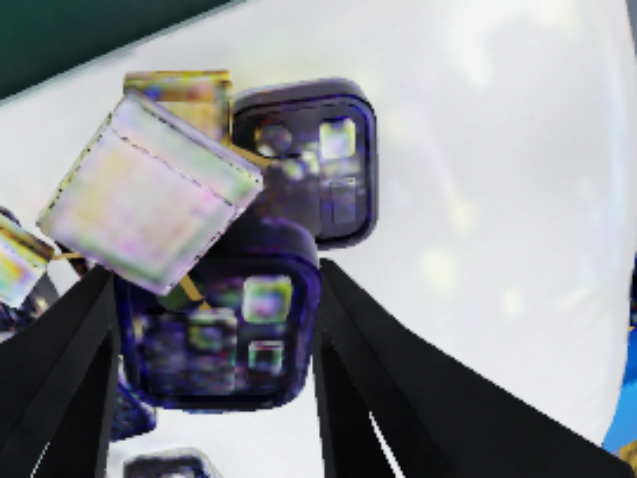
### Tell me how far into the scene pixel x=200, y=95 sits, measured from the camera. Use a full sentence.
The range from the camera to pixel x=200, y=95 is 12.1 cm.

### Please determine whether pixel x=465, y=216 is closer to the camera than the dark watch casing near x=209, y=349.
No

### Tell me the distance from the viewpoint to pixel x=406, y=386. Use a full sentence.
The estimated depth of pixel x=406, y=386 from the camera is 6.9 cm.

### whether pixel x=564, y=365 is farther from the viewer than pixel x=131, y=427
Yes

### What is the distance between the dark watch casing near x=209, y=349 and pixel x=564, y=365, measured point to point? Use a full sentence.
A string stretched from the dark watch casing near x=209, y=349 to pixel x=564, y=365 would measure 19.5 cm.

